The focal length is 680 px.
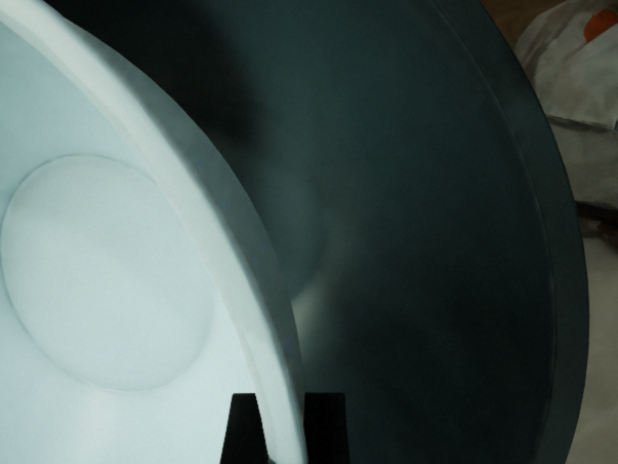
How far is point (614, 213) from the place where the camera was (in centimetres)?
92.7

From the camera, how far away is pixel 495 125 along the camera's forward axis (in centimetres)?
19.0

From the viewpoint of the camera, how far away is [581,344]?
0.174 metres

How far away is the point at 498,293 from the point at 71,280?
13.8cm

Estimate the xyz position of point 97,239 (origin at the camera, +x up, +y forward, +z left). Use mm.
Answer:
(-2, 198, 61)

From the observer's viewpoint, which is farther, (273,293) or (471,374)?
(471,374)

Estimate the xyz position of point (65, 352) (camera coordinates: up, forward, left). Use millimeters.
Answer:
(-38, 215, 77)

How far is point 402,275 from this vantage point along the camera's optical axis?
0.291 metres

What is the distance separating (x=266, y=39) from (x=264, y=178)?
0.215 ft

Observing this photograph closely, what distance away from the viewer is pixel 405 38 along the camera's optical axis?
220mm

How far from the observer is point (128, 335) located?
20.4 centimetres

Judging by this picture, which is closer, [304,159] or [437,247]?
[437,247]

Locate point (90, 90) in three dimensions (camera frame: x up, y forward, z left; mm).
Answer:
(19, 94, 30)

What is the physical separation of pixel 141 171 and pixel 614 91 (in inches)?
22.46

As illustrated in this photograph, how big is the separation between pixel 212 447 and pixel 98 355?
0.050m

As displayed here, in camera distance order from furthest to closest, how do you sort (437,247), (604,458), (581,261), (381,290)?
1. (604,458)
2. (381,290)
3. (437,247)
4. (581,261)

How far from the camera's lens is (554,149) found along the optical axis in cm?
16.3

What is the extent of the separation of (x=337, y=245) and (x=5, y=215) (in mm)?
151

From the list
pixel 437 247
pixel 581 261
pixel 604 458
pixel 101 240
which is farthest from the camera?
pixel 604 458

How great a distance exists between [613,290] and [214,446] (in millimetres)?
657

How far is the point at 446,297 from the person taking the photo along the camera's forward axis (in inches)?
10.50

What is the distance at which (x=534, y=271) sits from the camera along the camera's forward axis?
0.642 feet

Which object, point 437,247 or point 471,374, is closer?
point 471,374
